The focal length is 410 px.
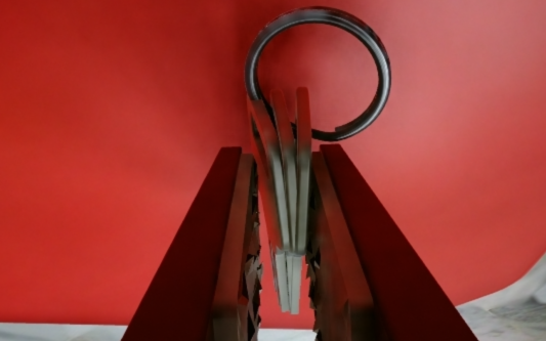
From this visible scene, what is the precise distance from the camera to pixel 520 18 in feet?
0.221

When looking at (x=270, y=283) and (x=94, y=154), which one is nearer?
(x=94, y=154)

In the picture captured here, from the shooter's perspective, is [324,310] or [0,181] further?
[0,181]

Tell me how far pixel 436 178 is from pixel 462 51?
3.1 cm

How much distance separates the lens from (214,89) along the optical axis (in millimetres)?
76

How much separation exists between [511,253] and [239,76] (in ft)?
0.296

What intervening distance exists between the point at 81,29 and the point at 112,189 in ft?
0.122

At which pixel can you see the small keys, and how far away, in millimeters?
[282, 199], 56 millimeters

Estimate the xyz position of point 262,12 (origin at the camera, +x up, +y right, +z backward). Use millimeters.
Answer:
(25, -2, -66)

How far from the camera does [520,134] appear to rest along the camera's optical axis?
0.084 meters

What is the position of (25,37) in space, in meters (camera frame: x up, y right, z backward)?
(0.022, -0.041, -0.068)

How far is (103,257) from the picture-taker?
10.9 cm

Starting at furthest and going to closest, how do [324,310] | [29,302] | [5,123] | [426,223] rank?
[29,302] > [426,223] > [5,123] > [324,310]

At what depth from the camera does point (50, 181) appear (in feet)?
0.297

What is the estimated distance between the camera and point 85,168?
0.088 metres

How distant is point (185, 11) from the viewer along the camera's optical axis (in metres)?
0.066

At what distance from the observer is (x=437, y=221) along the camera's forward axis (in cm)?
10.2

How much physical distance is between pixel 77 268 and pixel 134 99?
6.0 centimetres
